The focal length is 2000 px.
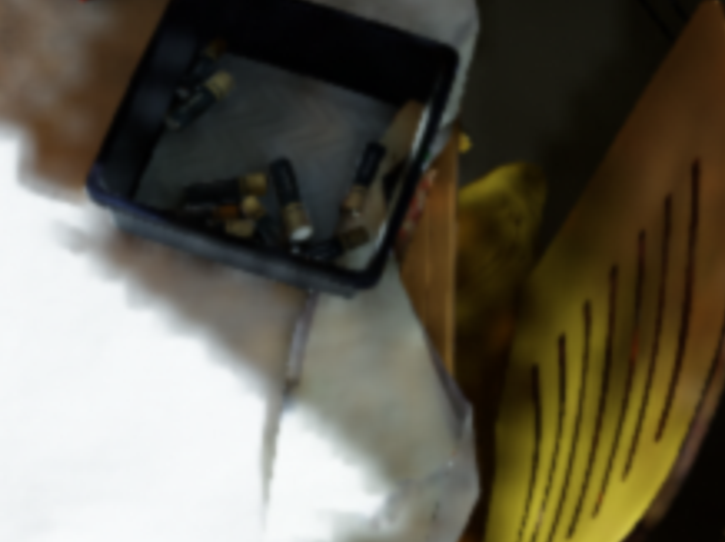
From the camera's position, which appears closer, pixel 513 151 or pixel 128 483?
pixel 128 483

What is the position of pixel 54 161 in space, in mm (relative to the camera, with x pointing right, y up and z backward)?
(-179, 64, -1169)

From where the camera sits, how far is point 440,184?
1.188m

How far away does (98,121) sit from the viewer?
1.186 meters

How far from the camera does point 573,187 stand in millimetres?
2133

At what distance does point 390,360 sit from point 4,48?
1.015 ft

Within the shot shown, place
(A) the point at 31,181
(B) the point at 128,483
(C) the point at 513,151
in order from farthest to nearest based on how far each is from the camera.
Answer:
(C) the point at 513,151 → (A) the point at 31,181 → (B) the point at 128,483

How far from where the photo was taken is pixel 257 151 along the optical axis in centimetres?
118.0

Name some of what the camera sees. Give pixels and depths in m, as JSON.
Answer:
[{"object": "white cloth", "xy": [18, 440], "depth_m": 1.072}, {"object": "black tray", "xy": [307, 58], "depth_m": 1.204}, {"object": "chair", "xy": [640, 427], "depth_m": 1.165}]

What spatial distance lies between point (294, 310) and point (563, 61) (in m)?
1.145

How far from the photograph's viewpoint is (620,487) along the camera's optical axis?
3.732 ft

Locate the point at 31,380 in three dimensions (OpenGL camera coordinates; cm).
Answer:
(-18.2, -6.0, -109.4)

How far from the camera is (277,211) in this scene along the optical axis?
1.160 metres

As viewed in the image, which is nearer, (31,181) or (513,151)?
(31,181)

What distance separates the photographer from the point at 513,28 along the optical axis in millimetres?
2235

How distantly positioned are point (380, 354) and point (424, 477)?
7.5cm

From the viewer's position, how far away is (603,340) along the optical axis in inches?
50.87

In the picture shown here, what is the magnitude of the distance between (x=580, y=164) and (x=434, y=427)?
1086 millimetres
